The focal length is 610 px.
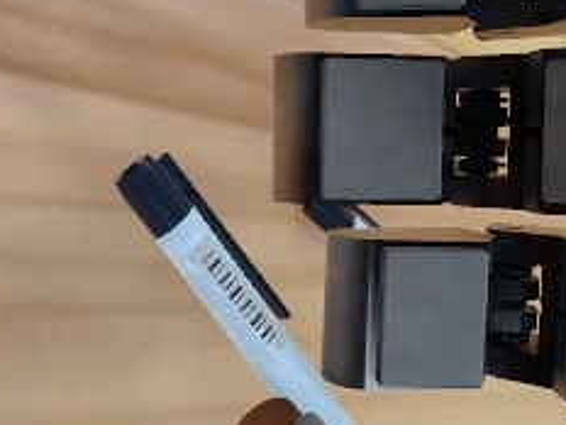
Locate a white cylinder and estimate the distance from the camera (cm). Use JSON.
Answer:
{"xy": [186, 230], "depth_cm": 11.2}

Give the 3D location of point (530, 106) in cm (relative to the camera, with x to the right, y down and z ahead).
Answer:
(4.8, -2.1, 11.7)

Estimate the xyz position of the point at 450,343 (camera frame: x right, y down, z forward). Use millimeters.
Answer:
(32, 24, 117)

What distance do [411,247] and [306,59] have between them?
0.132 feet

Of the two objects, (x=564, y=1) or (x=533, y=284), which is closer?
(x=564, y=1)

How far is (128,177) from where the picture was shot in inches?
4.28

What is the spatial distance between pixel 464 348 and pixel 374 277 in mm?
22

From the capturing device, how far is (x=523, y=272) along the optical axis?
12.9 centimetres

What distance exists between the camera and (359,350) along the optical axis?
118 millimetres

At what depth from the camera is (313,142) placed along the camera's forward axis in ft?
0.376

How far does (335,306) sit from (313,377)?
0.016 m

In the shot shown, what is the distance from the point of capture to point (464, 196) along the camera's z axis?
127 mm

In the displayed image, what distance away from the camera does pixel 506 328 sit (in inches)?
5.09

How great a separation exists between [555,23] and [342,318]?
0.068 m

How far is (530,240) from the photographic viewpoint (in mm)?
126

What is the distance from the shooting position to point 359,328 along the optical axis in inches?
4.63
